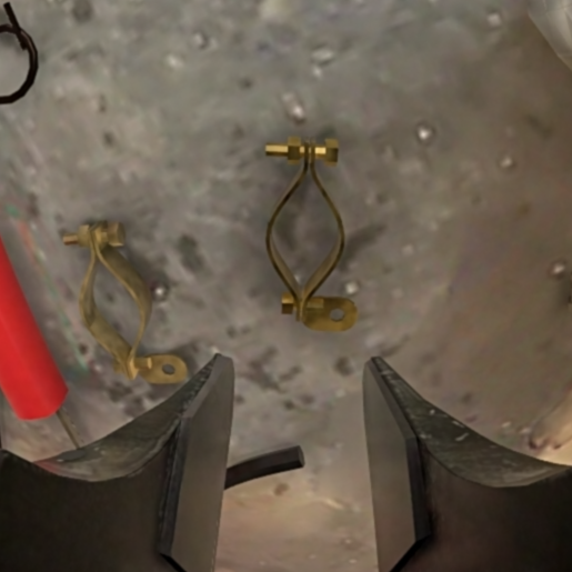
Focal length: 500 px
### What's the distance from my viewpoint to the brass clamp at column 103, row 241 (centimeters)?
17.2

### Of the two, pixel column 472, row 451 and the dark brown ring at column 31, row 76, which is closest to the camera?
pixel column 472, row 451

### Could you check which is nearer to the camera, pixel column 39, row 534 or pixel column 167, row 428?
pixel column 39, row 534

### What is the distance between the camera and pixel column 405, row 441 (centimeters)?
8.7

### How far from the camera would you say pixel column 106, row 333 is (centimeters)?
19.0

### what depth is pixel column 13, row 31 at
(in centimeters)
14.1

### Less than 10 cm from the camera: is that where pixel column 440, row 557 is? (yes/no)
yes

